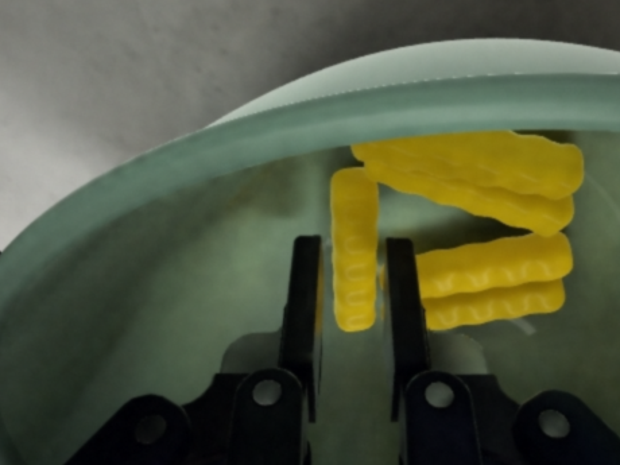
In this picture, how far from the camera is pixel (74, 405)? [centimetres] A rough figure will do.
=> Depth: 11 cm.
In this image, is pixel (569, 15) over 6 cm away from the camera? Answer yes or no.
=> Yes
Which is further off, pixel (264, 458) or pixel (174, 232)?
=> I think pixel (174, 232).
